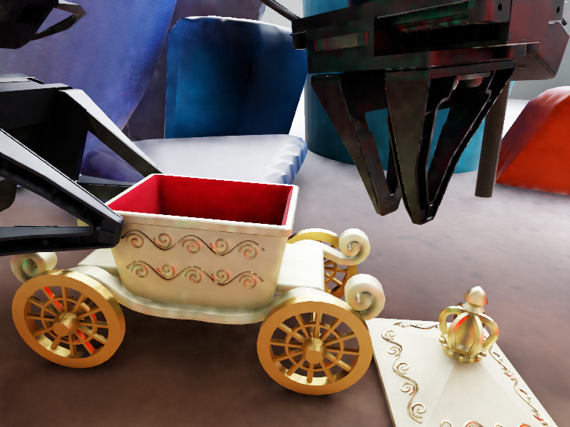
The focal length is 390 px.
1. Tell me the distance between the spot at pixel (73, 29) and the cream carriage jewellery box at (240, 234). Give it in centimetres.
about 35.8 cm
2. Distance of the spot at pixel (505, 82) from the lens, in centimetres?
about 17.9 cm
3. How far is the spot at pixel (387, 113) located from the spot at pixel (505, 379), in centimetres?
about 47.2 cm
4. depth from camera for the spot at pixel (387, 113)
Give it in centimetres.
about 59.9 cm
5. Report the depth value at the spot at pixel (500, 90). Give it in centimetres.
about 18.0 cm
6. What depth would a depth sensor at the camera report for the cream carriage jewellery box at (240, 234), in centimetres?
about 17.3 cm
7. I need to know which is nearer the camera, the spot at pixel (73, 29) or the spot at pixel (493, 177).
the spot at pixel (73, 29)
